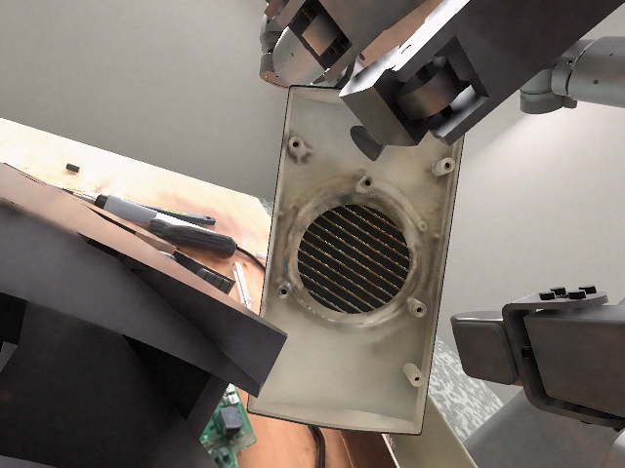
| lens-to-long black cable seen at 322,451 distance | 19.6 cm |
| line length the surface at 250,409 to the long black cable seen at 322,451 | 11.7 cm |
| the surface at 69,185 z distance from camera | 31.8 cm |
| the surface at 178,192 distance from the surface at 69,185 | 13.1 cm |
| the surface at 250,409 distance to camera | 11.5 cm |
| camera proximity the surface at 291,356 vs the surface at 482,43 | the surface at 482,43 |
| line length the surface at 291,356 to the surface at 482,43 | 12.1 cm |
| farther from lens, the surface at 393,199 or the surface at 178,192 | the surface at 178,192 |
